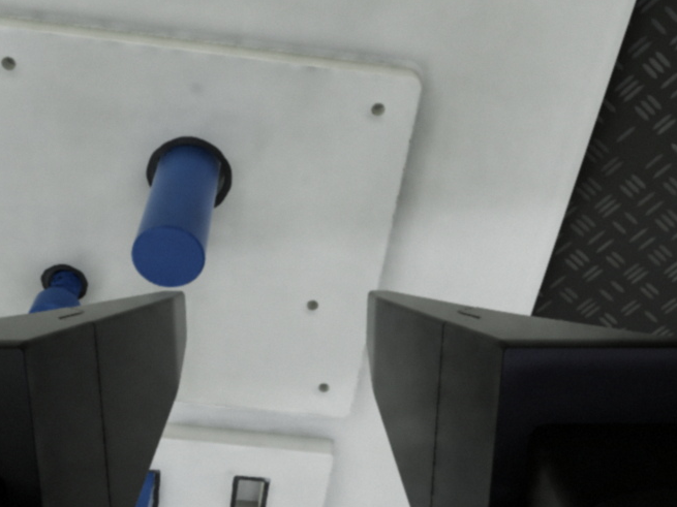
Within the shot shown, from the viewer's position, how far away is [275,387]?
25.7 cm

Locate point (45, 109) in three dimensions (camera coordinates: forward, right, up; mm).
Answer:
(207, -72, 35)

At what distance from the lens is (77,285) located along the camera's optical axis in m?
0.23

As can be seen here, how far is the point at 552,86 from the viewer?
0.22 meters

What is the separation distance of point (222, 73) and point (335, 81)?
0.03m

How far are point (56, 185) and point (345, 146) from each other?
7.6 cm

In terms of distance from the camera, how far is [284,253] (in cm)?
23.2

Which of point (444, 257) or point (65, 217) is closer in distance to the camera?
point (65, 217)

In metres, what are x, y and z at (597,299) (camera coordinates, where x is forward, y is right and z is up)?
(0.265, 0.079, -0.014)

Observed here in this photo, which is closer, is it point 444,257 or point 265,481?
point 444,257

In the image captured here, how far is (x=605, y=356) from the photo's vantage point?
90 millimetres

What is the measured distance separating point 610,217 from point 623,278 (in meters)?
0.02

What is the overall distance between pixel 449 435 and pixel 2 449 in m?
0.05

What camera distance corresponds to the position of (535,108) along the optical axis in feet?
0.73

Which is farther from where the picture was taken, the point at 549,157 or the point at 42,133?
the point at 549,157

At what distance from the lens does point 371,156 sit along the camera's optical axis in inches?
8.57

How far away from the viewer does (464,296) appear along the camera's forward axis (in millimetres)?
253
